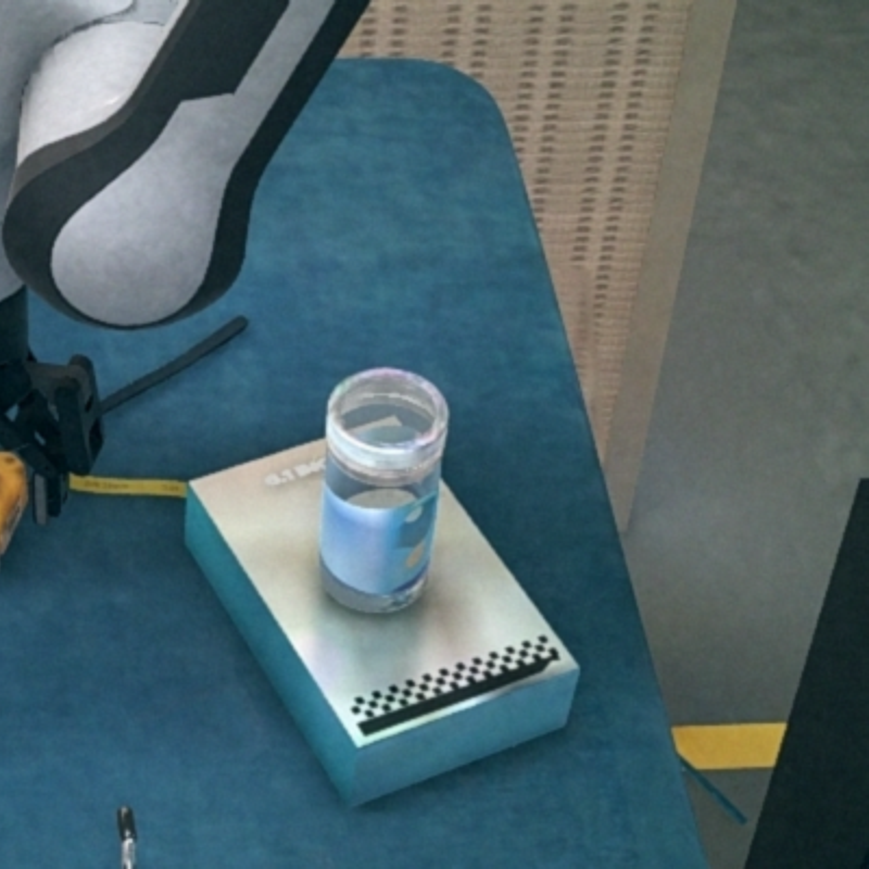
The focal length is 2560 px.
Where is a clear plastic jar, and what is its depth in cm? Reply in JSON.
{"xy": [359, 546], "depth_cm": 120.3}
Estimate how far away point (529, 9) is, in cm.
198.3
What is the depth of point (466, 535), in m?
1.272
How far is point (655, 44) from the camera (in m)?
2.012
